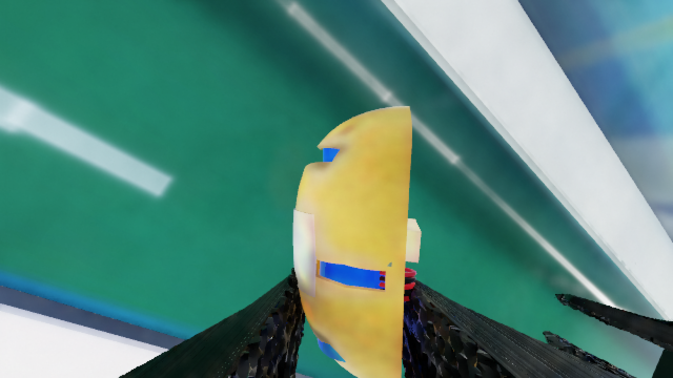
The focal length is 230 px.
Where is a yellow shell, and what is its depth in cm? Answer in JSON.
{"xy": [355, 174], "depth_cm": 6.2}
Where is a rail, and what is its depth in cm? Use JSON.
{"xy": [541, 99], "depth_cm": 22.6}
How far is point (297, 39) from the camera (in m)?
0.156
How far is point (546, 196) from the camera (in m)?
0.265
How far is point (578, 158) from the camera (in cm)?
25.8
